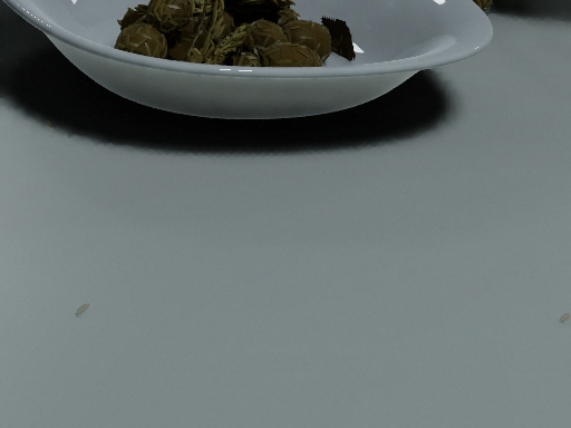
The depth at pixel x=283, y=376 is 43.9 cm.
Of pixel x=106, y=395 and pixel x=16, y=115, the one with the larger depth is pixel x=16, y=115.
Between pixel x=279, y=220 and pixel x=425, y=416, the one more in the foreground is pixel x=425, y=416.
